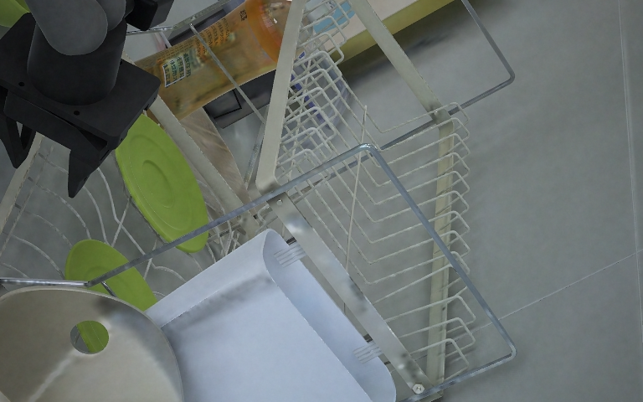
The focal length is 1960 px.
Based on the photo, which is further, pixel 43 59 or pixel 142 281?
pixel 142 281

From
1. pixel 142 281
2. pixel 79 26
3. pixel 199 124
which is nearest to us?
pixel 79 26

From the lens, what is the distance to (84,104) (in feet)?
4.068

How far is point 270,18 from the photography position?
1639 millimetres

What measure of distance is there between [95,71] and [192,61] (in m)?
0.447

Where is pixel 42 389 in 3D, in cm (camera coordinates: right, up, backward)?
(-18.1, -12.2, -127.2)

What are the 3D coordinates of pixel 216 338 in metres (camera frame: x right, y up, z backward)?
(-0.067, -0.087, -1.248)

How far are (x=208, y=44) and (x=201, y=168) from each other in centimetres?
10.8

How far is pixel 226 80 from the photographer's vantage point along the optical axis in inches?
65.69

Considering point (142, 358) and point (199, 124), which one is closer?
point (142, 358)

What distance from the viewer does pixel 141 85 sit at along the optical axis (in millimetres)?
1265

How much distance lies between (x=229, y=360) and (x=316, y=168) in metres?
0.138

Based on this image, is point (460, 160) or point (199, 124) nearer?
point (460, 160)

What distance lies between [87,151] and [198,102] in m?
0.443

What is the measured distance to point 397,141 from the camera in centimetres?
166.4

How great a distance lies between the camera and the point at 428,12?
1925 millimetres

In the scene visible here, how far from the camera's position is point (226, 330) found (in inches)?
48.92

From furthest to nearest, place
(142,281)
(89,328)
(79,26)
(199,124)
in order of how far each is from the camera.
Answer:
(199,124), (142,281), (89,328), (79,26)

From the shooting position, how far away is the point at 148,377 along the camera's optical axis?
4.120ft

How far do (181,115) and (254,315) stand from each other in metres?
0.490

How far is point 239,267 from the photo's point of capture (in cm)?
122.6

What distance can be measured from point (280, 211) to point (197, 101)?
1.491 feet

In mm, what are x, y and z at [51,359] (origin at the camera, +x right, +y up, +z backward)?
(-174, -102, -1264)
